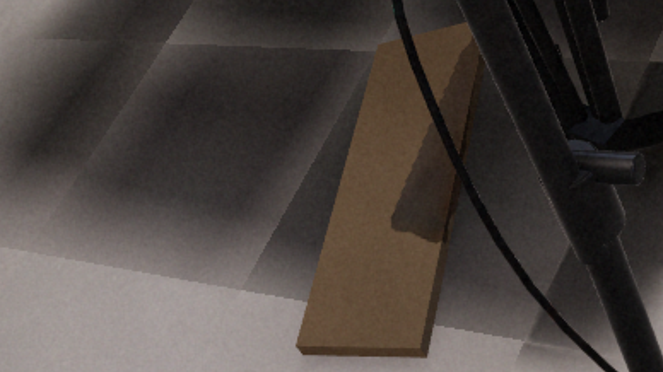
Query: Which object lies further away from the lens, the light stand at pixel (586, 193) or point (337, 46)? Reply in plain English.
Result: The more distant is point (337, 46).
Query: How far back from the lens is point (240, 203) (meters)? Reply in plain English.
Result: Point (240, 203) sits about 1.71 metres away.
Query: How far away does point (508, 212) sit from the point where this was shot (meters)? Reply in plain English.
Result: About 1.49 metres from the camera.
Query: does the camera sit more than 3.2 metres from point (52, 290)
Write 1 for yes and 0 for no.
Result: 0
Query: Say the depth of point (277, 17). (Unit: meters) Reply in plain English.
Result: Depth: 1.94 metres.
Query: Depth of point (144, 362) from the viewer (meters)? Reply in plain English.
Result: I'd say 1.60 metres.
